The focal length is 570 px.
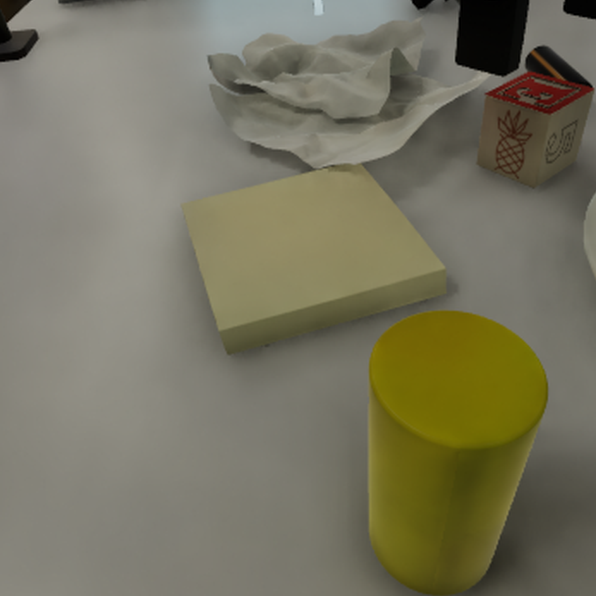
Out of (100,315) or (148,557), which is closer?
(148,557)

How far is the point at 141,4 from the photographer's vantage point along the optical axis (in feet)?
1.622

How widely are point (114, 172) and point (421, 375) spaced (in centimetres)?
22.9

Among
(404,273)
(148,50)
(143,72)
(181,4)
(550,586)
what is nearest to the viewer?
(550,586)

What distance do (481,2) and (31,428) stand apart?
0.196 metres

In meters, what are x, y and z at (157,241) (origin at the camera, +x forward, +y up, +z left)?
(0.234, 0.023, 0.058)

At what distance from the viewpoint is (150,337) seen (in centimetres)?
19.3

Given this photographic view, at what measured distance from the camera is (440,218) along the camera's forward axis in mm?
228

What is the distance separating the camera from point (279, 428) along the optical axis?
0.161m

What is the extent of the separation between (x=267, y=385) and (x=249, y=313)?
2.4 cm

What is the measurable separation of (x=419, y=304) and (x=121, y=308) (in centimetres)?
10.6

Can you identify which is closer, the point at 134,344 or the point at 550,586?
the point at 550,586

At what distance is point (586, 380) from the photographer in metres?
0.165

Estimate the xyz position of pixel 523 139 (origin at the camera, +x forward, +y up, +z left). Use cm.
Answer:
(22.9, 6.1, -8.7)

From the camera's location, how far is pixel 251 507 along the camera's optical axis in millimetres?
144

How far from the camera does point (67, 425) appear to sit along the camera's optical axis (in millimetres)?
168

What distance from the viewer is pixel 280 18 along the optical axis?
429 millimetres
